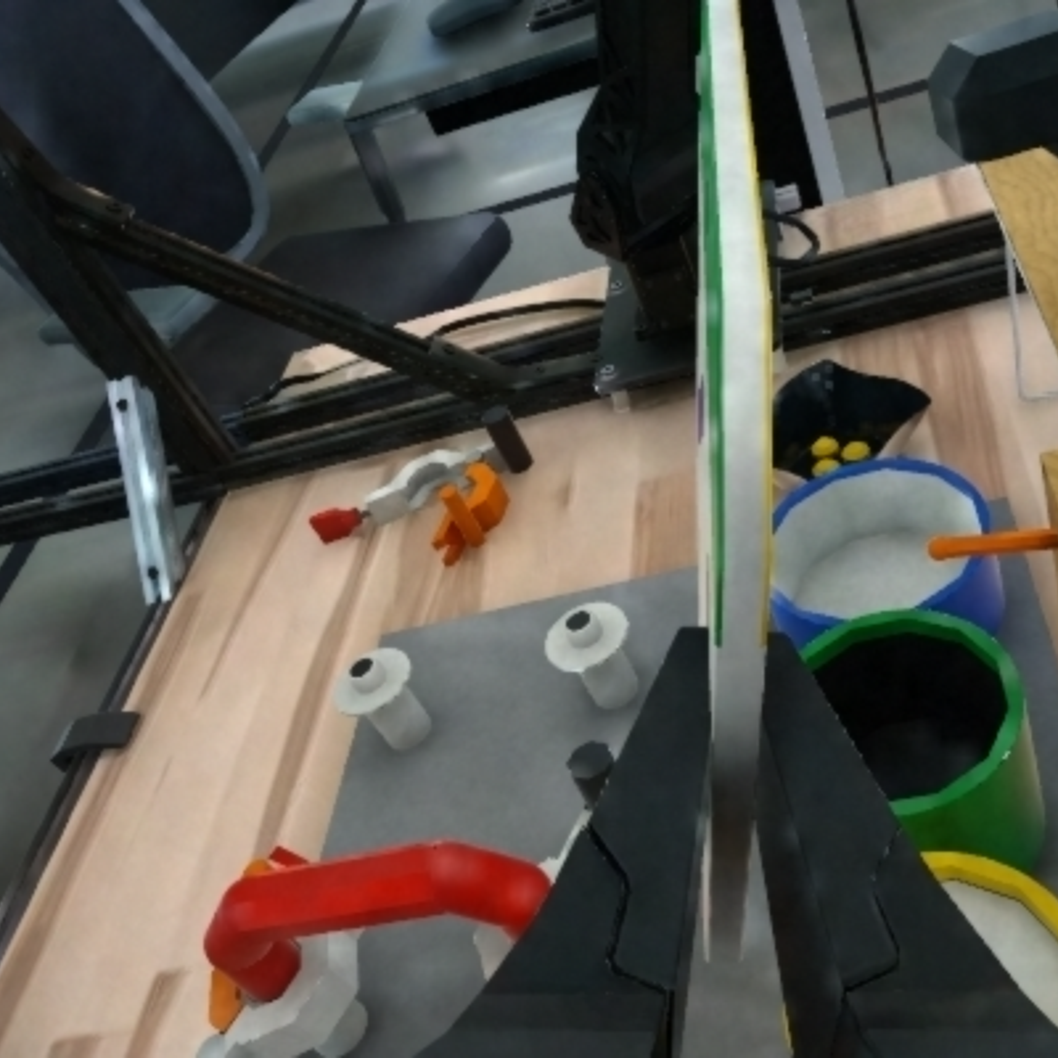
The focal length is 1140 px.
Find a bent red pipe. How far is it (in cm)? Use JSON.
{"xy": [347, 884], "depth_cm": 37.8}
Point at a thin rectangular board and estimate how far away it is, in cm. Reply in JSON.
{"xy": [741, 612], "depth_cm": 10.7}
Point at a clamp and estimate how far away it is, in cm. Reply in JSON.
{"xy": [395, 498], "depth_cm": 72.4}
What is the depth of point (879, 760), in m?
0.46
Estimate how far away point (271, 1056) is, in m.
0.42
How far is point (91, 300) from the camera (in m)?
0.73
